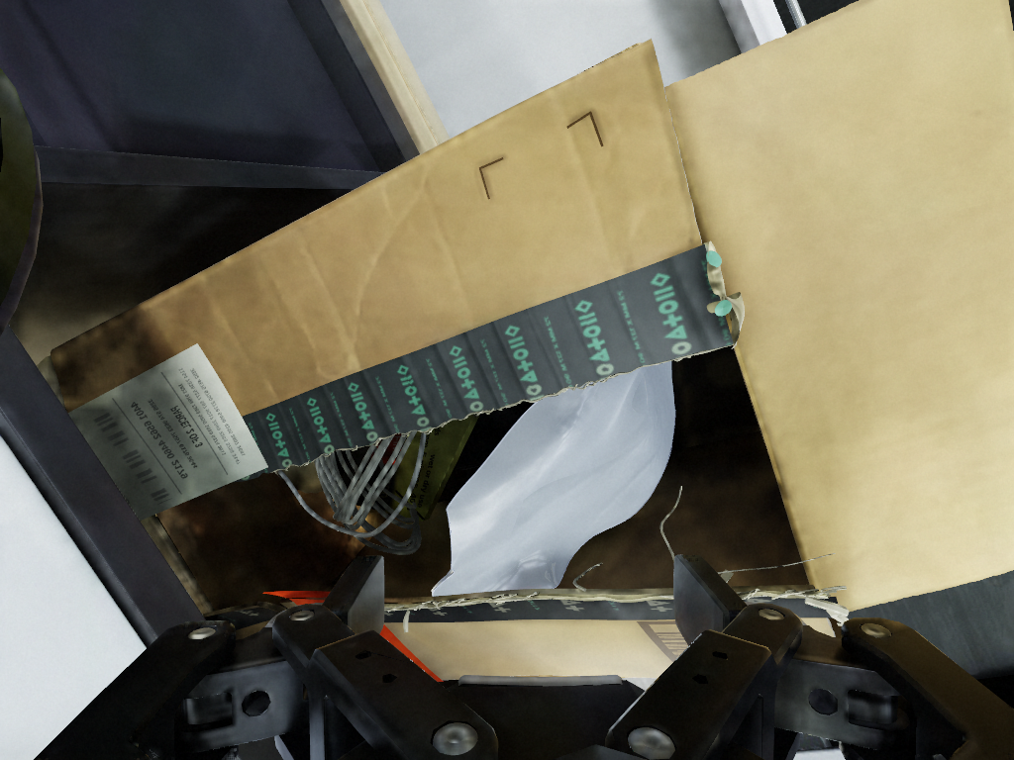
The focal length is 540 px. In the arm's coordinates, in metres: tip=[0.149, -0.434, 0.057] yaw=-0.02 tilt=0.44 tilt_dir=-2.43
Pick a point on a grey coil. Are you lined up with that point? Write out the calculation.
Grey coil: at (346, 504)
Where the gripper would land: (595, 429)
Offset right in the picture ≈ -0.160 m
Offset up in the picture ≈ -0.079 m
Picture right, in the arm's axes = (cos(yaw), sin(yaw)) = (cos(-0.02), sin(-0.02)) = (1.000, -0.020)
Picture up, in the arm's axes = (-sin(yaw), cos(yaw)) = (0.020, 1.000)
Move = offset right × picture right + offset up × picture up = -0.160 × (1.000, -0.020) + (-0.079) × (0.020, 1.000) = (-0.162, -0.076) m
New position = tip + move = (0.149, -0.434) + (-0.162, -0.076) = (-0.013, -0.510) m
Length of the move = √((-0.162)² + (-0.076)²) = 0.179 m
Lined up (within 0.02 m)? 0.179 ≥ 0.02, so no
